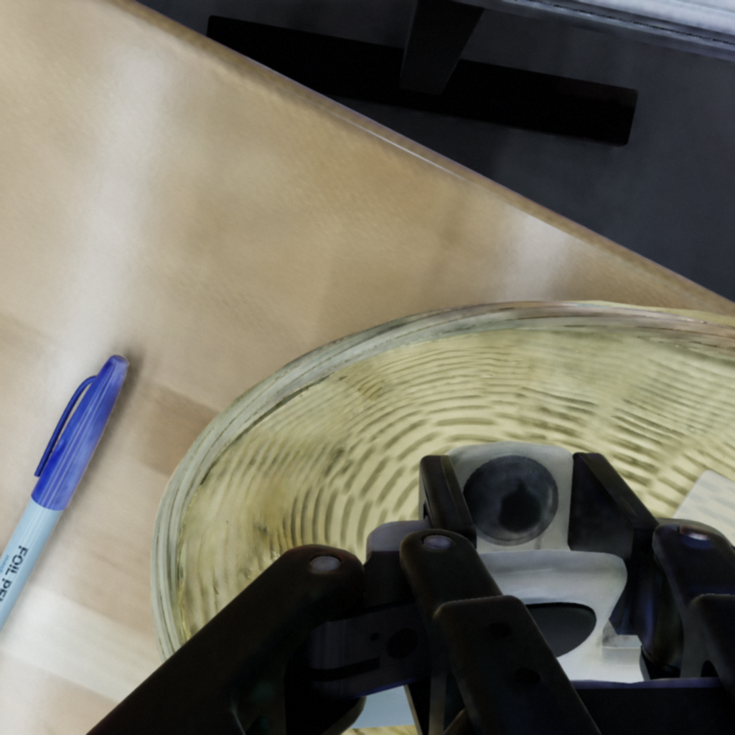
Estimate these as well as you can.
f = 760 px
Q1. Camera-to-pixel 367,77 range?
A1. 40.8 inches

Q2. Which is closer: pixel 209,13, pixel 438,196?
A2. pixel 438,196

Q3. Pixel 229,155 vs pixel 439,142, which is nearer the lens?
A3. pixel 229,155

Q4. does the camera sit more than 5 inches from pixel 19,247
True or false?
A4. true

